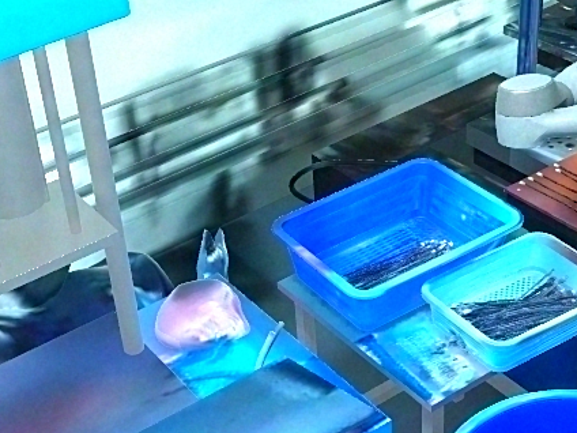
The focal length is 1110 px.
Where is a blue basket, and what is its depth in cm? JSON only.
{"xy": [376, 223], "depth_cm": 254.1}
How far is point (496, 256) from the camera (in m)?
2.313
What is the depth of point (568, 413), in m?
2.115
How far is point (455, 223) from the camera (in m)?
2.500
